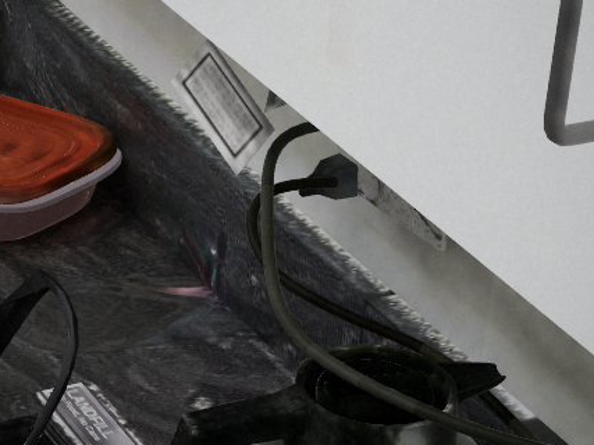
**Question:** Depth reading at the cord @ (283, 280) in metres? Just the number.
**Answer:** 1.56

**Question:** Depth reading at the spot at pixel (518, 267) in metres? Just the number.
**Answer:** 0.93

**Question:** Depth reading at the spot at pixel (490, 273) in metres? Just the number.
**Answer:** 1.57

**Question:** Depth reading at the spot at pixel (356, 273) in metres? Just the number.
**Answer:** 1.69

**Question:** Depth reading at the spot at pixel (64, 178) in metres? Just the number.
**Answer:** 1.88

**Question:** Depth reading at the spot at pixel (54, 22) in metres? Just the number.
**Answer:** 2.01

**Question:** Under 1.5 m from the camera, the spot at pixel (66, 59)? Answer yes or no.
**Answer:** No.

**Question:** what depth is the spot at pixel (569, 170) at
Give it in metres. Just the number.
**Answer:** 0.90

